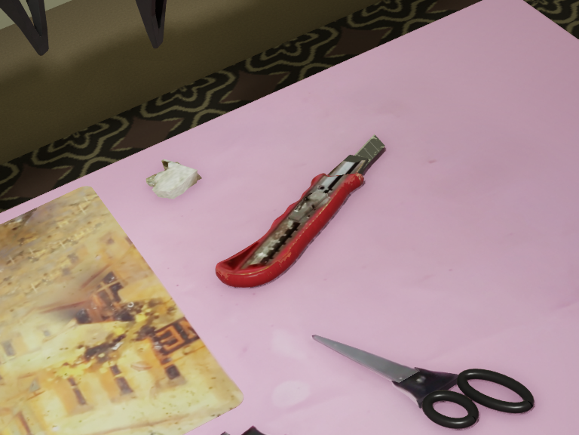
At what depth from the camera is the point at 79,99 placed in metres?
2.845

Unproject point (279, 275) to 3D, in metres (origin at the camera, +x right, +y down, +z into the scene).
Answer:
(-0.008, 0.045, 1.150)

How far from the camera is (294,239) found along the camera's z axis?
3.812ft

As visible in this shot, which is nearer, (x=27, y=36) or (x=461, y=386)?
(x=461, y=386)

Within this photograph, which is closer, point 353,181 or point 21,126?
point 353,181

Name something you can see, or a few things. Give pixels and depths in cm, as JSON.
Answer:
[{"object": "black-handled scissors", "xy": [435, 385], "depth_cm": 101.6}, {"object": "pale angular chunk", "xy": [169, 187], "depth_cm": 125.3}, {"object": "red utility knife", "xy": [255, 260], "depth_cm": 115.1}]

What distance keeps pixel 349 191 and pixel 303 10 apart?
176.8 centimetres

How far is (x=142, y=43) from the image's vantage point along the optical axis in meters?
2.961

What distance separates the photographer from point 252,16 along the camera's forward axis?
116.31 inches

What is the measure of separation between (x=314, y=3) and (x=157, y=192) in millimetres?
1739

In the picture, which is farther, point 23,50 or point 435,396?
point 23,50

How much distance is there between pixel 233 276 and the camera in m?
1.143

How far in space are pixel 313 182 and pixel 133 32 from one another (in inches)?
72.85

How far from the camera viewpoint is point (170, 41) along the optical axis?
2945 millimetres

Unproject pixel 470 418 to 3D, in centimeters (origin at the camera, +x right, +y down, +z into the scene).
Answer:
(12.1, 13.4, 98.5)

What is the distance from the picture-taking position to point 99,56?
2.956 meters

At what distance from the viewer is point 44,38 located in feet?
3.987

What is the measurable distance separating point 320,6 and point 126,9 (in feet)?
1.417
